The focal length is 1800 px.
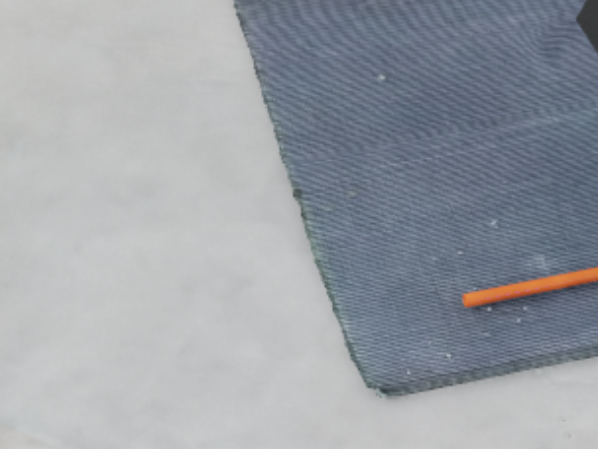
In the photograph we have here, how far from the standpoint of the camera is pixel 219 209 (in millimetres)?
1197

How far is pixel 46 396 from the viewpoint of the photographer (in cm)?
108.0

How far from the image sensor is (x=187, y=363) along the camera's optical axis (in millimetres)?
1096

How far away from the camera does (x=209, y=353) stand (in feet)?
3.612

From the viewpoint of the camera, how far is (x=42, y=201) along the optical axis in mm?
1209

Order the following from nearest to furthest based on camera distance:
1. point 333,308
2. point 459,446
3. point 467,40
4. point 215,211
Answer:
1. point 459,446
2. point 333,308
3. point 215,211
4. point 467,40

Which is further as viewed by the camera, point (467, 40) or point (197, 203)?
point (467, 40)

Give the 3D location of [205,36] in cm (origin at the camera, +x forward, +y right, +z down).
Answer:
(134.0, -6.9, -13.9)

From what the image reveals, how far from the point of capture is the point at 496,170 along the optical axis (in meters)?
1.214

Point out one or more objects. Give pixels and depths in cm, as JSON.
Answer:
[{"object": "orange straw", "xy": [504, 290], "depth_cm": 111.7}]

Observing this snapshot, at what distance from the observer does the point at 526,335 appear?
109.9cm

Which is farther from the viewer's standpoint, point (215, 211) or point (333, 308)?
point (215, 211)

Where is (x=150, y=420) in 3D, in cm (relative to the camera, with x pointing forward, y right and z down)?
(106.3, -8.7, 11.5)

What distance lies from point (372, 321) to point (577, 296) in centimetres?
13.0

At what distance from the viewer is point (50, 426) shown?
1062mm

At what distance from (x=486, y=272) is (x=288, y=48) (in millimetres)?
274

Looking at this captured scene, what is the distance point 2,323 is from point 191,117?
22.6 centimetres

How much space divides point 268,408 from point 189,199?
195 millimetres
